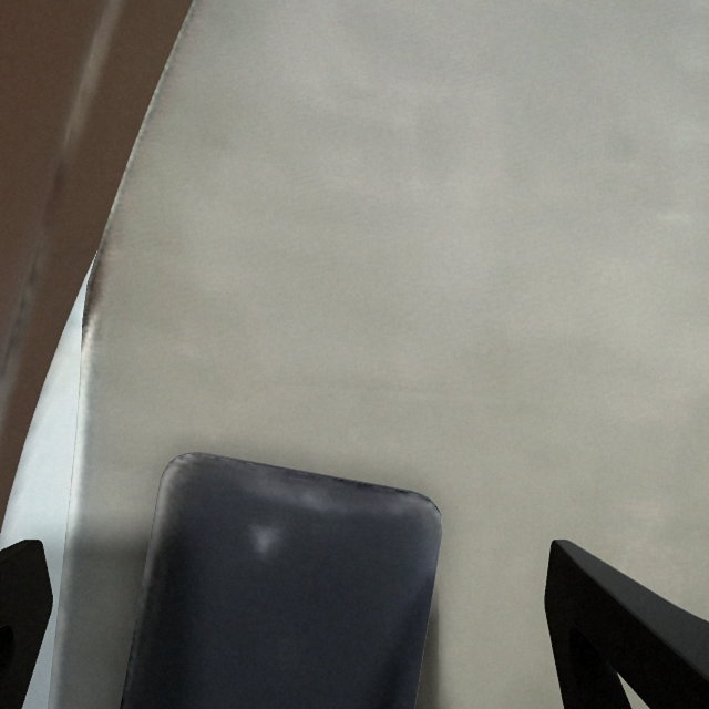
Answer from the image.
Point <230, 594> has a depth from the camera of 18.6 cm.
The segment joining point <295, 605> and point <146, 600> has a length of 3.6 cm.
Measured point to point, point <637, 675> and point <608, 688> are 2.4 cm apart.
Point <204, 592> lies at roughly 18.6 cm from the camera.
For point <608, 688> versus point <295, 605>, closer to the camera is point <608, 688>.
